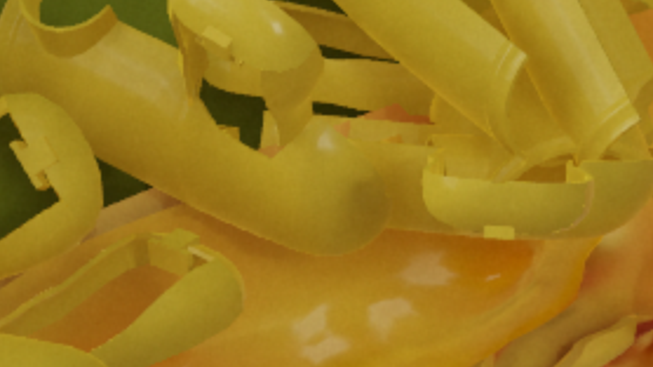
point [517, 332] distance from lens (meters)	1.4
point [576, 349] distance to camera (meters)	1.4
depth of point [1, 57] (meters)	1.3
point [555, 67] z-depth (meters)	1.3
measured depth of point [501, 210] (meters)	1.2
